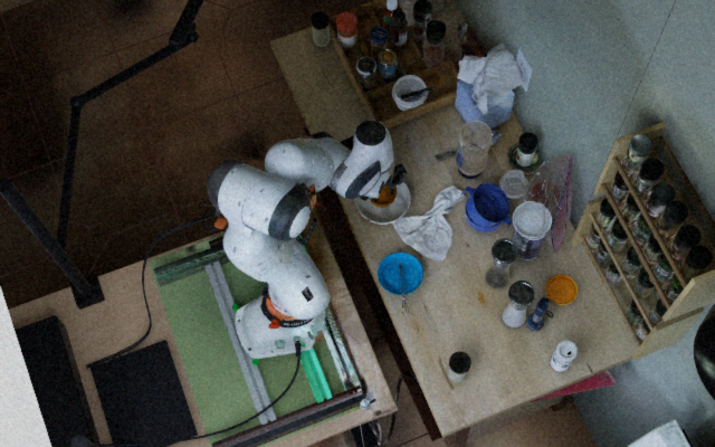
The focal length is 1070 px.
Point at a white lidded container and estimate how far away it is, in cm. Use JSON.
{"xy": [537, 218], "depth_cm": 255.0}
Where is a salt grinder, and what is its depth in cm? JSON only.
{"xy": [522, 291], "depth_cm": 250.1}
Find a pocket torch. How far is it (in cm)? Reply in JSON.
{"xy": [539, 323], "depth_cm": 261.7}
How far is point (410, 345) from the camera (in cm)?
265.1
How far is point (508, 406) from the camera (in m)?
2.587
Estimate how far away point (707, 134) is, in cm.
192.4
